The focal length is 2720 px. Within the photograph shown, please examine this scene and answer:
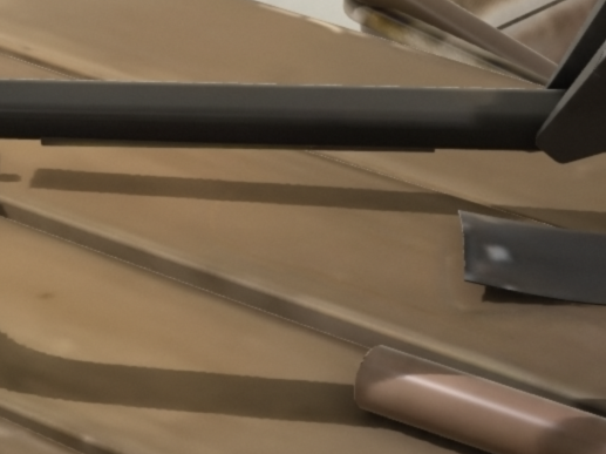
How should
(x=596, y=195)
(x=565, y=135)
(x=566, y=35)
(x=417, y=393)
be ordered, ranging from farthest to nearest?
(x=566, y=35) > (x=596, y=195) > (x=417, y=393) > (x=565, y=135)

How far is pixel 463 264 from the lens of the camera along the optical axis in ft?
2.985

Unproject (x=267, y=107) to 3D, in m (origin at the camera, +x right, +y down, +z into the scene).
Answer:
(-0.010, -0.035, 0.784)

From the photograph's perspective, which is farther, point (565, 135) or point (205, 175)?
point (205, 175)

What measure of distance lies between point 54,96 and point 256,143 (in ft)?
0.204

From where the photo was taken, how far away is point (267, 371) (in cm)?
85.6

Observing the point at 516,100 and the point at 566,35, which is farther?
the point at 566,35

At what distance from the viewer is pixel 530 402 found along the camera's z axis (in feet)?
2.628

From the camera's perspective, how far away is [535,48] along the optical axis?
1334 mm

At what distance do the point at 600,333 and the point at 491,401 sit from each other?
8.0 cm

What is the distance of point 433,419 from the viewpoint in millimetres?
813

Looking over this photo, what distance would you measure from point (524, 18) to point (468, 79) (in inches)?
11.01

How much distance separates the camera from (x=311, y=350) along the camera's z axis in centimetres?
86.7

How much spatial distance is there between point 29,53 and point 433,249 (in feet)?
0.709

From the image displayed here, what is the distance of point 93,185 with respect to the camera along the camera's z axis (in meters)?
0.958

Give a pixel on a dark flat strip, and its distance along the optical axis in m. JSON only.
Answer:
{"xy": [593, 280], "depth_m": 0.897}

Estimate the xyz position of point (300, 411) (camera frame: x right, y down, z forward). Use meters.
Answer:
(-0.001, 0.057, 0.837)

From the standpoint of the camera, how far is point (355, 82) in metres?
1.035
